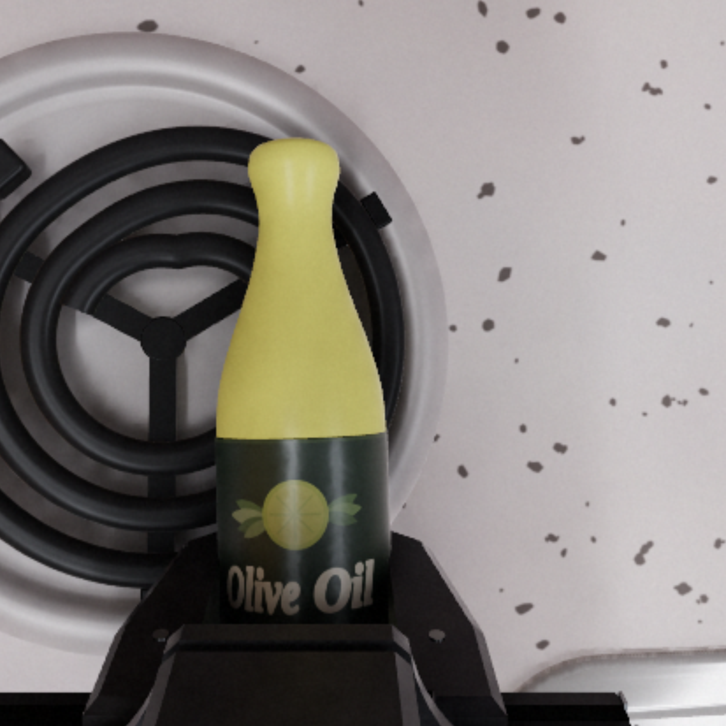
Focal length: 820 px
(1) Need depth of the yellow bottle at pixel (292, 529) from the camera. [centimetres]
Solution: Roughly 14.0 centimetres.
(2) Need depth of pixel (493, 621) from the camera. [centimetres]
Solution: Roughly 19.7 centimetres.
(3) Need depth of pixel (74, 654) from the camera. [centimetres]
Solution: Roughly 18.0 centimetres.
(4) Need depth of pixel (297, 319) from the camera. [centimetres]
Solution: Roughly 14.6 centimetres.
(5) Need depth of pixel (464, 88) from the camera. [centimetres]
Solution: Roughly 19.9 centimetres.
